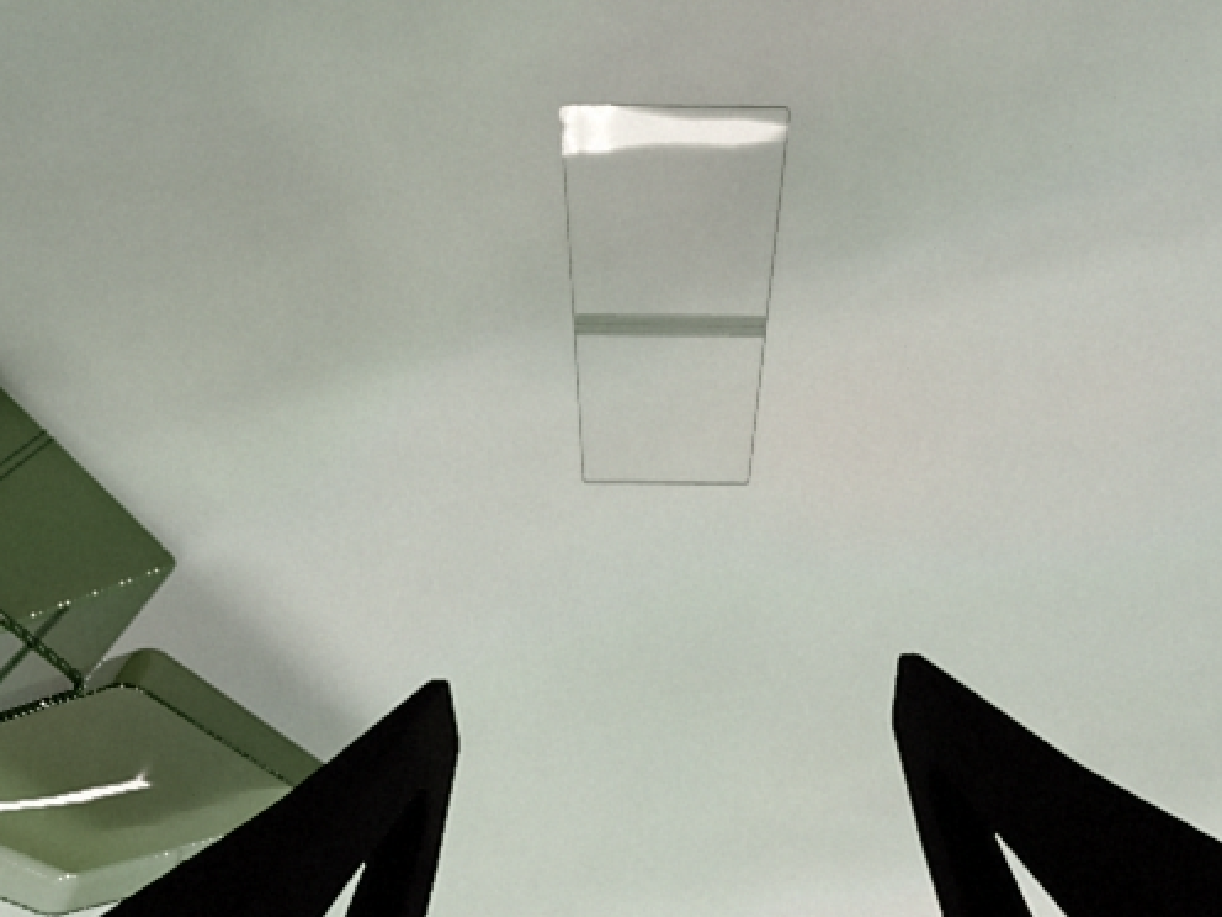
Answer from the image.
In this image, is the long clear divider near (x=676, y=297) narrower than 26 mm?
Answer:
No
